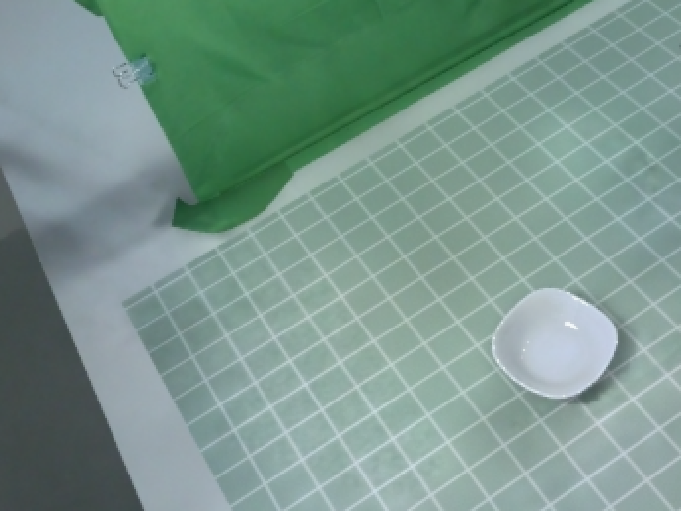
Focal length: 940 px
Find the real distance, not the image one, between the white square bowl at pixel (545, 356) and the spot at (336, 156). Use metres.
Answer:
approx 0.42 m
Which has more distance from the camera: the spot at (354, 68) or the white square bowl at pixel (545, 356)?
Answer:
The spot at (354, 68), by depth.
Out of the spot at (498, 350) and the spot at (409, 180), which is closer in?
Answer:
The spot at (498, 350), I think.
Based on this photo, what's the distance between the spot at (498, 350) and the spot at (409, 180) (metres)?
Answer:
I'd say 0.30 m.
